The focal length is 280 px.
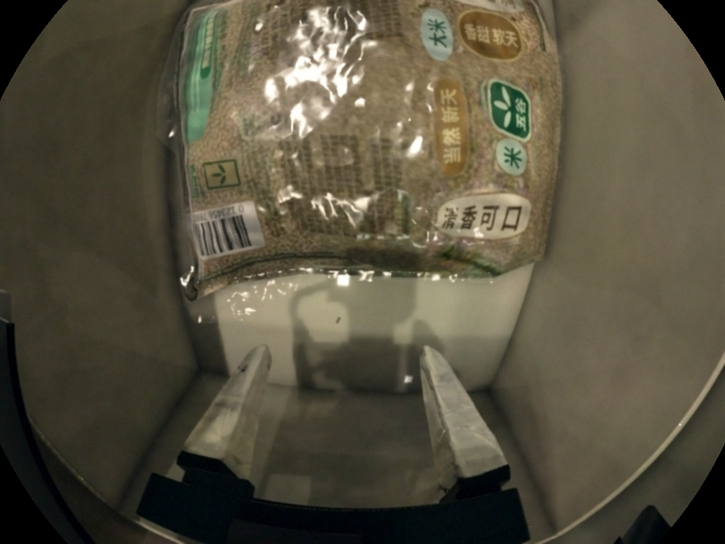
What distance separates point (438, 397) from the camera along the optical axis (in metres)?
0.096

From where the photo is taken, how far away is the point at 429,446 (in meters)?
0.164

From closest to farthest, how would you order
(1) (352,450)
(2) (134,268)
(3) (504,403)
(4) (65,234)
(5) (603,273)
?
(4) (65,234) → (5) (603,273) → (2) (134,268) → (1) (352,450) → (3) (504,403)

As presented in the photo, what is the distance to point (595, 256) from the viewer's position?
114 mm

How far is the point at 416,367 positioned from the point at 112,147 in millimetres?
251

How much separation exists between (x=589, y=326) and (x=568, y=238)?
2.19 inches

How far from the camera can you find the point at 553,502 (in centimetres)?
9.9

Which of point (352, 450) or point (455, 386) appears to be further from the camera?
point (352, 450)

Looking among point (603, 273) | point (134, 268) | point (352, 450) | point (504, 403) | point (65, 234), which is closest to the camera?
point (65, 234)

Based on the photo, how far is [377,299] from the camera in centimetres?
18.3

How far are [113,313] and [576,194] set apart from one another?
27.9 cm

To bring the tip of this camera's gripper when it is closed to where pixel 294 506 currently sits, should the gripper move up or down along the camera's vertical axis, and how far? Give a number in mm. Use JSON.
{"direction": "down", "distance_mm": 31}

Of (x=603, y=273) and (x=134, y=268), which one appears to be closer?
(x=603, y=273)

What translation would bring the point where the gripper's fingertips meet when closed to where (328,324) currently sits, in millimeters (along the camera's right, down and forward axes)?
(-16, -4, 63)

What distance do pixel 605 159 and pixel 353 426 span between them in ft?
0.773

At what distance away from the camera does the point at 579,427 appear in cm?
10.4

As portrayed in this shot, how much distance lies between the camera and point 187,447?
6.7 cm

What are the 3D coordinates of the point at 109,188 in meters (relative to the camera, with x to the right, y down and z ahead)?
(-0.134, -0.044, 0.098)

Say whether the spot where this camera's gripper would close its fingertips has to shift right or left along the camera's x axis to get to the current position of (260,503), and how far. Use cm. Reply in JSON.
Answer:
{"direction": "left", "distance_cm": 1.7}

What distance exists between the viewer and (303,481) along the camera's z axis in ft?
0.434

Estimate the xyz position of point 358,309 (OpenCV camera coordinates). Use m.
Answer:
(-0.003, 0.025, 0.185)

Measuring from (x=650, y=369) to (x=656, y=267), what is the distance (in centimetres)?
4.5

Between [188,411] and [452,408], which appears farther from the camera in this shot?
[188,411]

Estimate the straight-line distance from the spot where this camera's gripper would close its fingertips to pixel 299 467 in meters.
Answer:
0.090

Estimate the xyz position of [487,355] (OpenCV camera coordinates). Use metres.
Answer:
(0.102, 0.069, 0.204)

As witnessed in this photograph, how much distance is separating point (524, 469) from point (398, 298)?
0.518ft

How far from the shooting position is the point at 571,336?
128 millimetres
